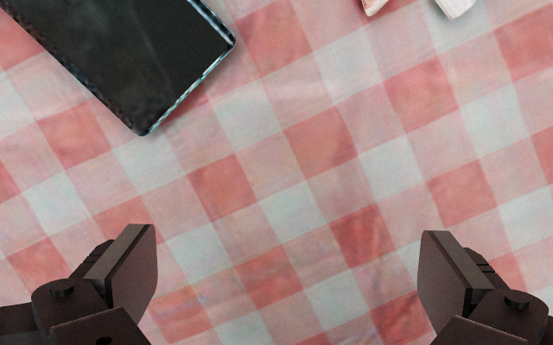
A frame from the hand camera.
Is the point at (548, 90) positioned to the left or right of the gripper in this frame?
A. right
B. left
A
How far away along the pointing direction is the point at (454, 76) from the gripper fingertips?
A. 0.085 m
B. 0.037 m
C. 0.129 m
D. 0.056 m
C
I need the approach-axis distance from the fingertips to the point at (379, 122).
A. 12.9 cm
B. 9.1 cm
A
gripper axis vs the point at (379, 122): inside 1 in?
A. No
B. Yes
A
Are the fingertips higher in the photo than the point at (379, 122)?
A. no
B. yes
A
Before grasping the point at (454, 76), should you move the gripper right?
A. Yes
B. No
A
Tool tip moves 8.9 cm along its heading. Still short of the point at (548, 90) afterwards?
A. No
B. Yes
B
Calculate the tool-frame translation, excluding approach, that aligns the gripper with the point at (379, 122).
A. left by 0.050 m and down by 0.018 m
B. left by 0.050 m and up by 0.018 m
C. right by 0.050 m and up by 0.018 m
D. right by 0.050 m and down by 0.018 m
C
